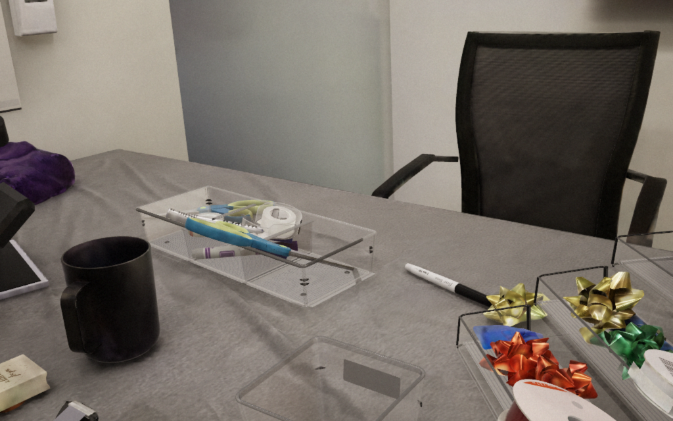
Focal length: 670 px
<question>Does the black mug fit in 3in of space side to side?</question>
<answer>no</answer>
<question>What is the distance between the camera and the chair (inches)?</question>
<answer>As far as I can tell, the chair is 61.1in from the camera.</answer>
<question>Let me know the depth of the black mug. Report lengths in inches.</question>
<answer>The distance between the camera and the black mug comes out to 24.7in.</answer>
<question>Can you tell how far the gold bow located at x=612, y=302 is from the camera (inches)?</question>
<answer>The photo places the gold bow located at x=612, y=302 at a depth of 23.0in.</answer>
